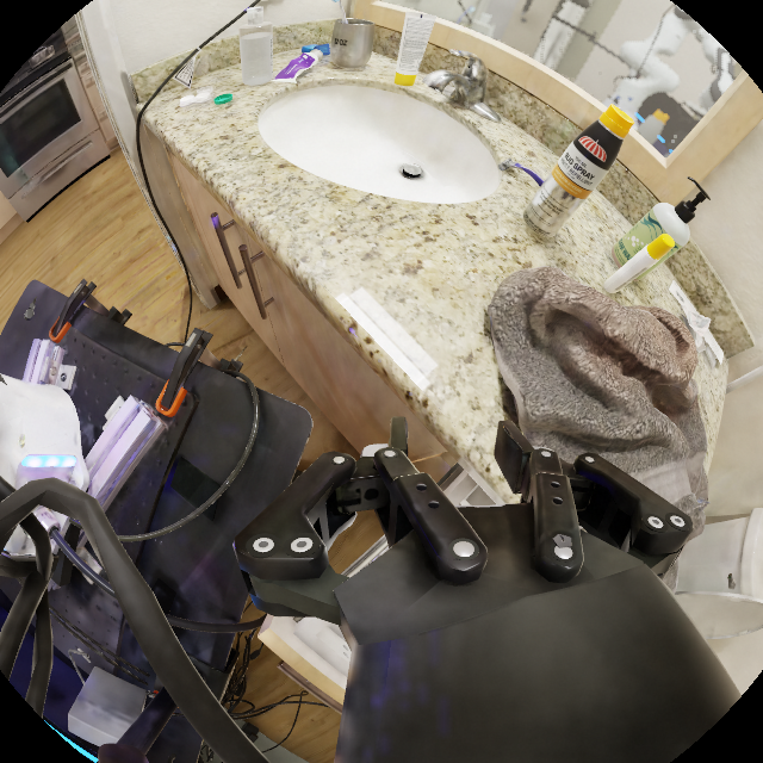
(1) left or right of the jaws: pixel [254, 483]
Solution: left
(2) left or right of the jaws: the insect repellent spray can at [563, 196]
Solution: right
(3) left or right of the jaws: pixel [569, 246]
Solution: right
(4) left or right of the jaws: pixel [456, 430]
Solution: right
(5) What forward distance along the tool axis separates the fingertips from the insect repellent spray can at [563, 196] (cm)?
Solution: 19.4
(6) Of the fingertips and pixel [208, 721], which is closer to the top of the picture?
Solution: the fingertips
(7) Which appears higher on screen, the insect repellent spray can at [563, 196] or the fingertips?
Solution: the insect repellent spray can at [563, 196]
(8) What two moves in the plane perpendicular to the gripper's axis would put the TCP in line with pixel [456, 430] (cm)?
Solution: right by 2.2; down by 4.1
